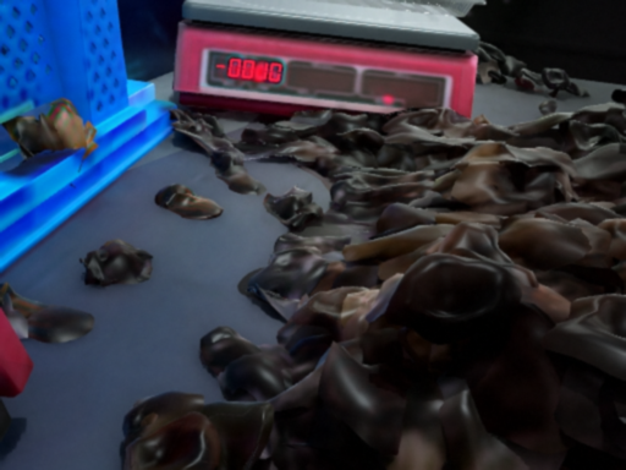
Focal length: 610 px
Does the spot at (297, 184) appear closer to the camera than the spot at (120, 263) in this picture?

No.

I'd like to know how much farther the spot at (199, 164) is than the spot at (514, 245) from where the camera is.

~216mm.

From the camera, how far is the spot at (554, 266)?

~276mm.

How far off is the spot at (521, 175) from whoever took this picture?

~357mm.

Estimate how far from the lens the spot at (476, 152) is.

~378mm.

